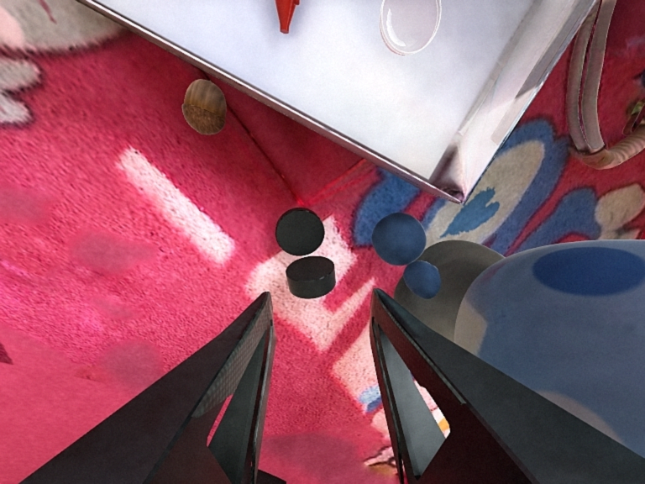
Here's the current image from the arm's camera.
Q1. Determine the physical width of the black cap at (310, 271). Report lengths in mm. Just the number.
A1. 30

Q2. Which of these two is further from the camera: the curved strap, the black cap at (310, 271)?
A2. curved strap

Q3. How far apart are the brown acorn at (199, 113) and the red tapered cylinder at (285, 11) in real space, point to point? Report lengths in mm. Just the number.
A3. 58

